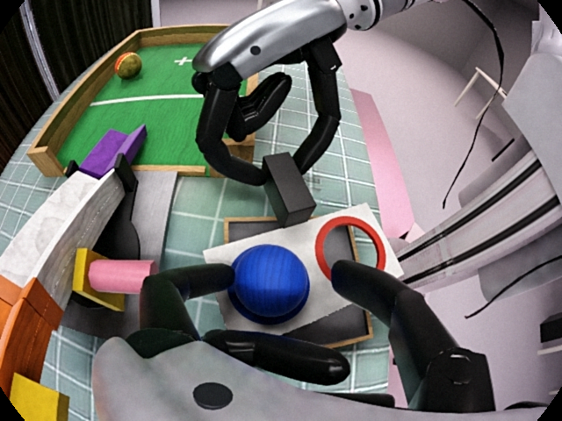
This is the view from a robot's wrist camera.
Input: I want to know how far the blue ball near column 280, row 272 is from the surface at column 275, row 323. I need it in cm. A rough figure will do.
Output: 4
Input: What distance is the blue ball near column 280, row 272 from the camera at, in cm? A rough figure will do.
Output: 11
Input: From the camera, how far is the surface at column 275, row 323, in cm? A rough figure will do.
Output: 12
